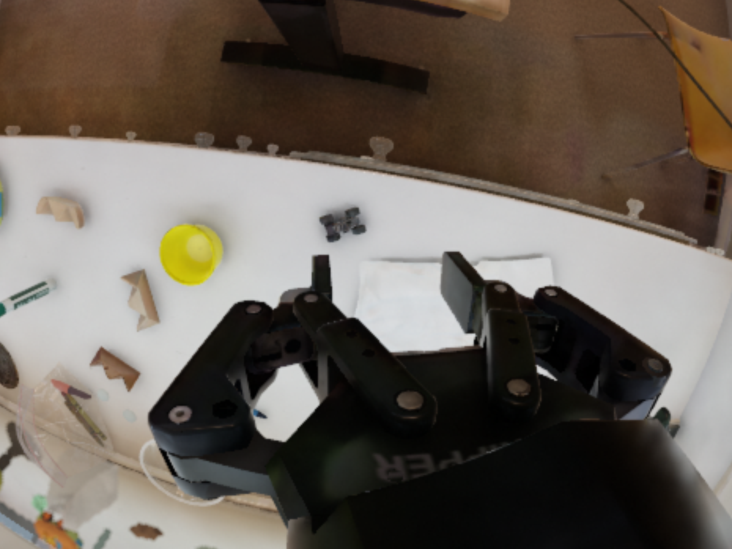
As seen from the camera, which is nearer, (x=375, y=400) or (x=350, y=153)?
(x=375, y=400)

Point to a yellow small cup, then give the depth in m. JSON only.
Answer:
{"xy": [194, 249], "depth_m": 0.356}

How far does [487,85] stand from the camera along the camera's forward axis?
3.614ft

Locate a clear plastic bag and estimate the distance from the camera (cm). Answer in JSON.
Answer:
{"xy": [62, 433], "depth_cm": 35.2}

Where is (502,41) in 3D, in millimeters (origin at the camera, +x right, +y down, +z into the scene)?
(476, -751, 1057)

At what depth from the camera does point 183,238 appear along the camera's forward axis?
0.35 meters

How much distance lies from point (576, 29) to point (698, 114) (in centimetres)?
57.4

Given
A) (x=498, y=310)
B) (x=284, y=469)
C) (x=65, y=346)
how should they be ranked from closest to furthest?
(x=284, y=469)
(x=498, y=310)
(x=65, y=346)

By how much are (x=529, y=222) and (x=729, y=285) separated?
38.1cm

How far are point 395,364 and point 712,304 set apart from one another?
581 mm

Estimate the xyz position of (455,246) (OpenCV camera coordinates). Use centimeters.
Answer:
(8.7, -2.6, 36.5)

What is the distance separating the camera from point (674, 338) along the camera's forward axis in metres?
0.41

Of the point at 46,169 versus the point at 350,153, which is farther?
the point at 350,153

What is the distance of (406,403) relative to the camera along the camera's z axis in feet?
0.25

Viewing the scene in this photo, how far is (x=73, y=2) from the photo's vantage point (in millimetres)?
930

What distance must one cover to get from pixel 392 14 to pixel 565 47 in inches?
24.44

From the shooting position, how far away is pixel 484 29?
3.427ft

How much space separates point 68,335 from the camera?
1.285ft

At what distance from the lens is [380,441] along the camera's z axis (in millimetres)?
74
